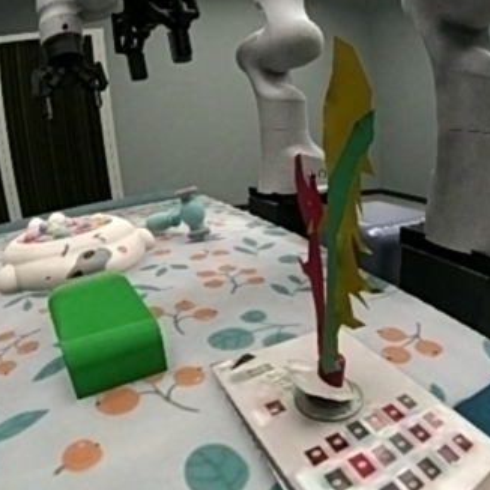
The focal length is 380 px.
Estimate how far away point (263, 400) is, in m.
0.212
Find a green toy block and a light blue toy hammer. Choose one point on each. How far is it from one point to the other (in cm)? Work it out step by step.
Green toy block: at (99, 343), depth ≈ 23.4 cm
Light blue toy hammer: at (163, 221), depth ≈ 59.3 cm
Gap across the image ≈ 15.2 cm
Depth gap = 59.3 - 23.4 = 35.9 cm
Straight-line distance = √(gap across the image² + depth gap²) = √(15.2² + 35.9²) = 39.0 cm
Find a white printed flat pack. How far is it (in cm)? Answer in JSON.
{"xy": [352, 475], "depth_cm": 15.4}
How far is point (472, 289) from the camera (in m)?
0.366
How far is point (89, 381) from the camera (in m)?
0.234
